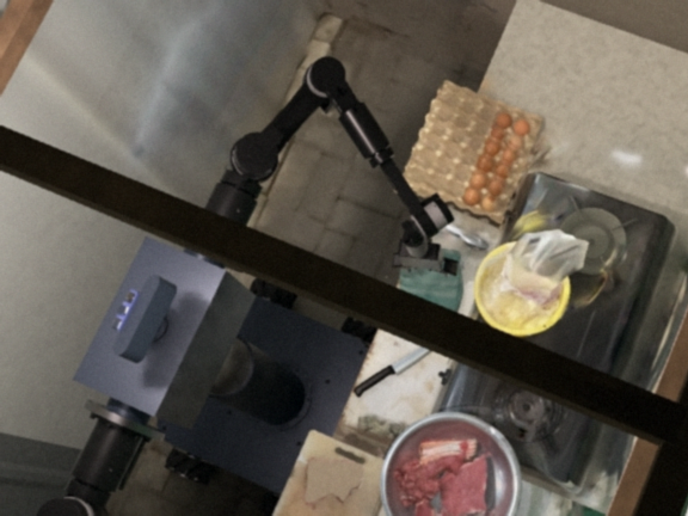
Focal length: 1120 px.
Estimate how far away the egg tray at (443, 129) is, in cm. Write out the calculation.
Actual span: about 28.7 cm
Edges: (419, 132), (521, 173)
Apparent span = sqrt((521 - 419)^2 + (173 - 132)^2) = 110 px
Distance from the camera = focal length * actual span / apparent span = 1120 * 28.7 / 110 = 292.2 cm
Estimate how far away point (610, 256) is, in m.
2.69
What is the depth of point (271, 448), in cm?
309.5
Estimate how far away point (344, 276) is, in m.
1.17
